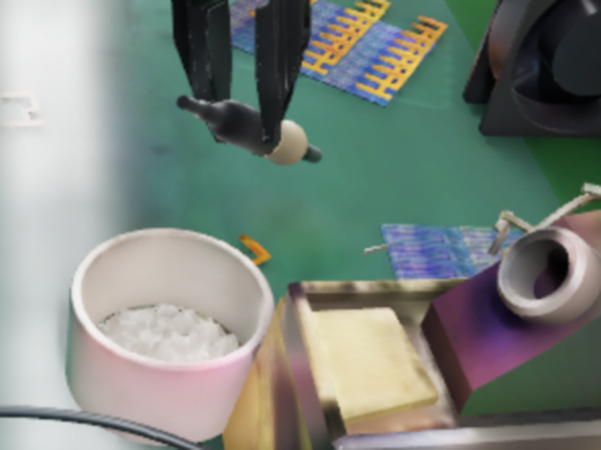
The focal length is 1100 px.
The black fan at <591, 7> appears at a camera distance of sixty-five centimetres.
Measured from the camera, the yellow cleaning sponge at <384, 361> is thirty-seven centimetres away.
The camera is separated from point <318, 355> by thirty-six centimetres.
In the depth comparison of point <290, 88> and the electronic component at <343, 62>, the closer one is point <290, 88>.
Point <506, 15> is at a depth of sixty-six centimetres.
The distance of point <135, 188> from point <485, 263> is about nineteen centimetres.
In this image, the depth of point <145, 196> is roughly fifty-eight centimetres.
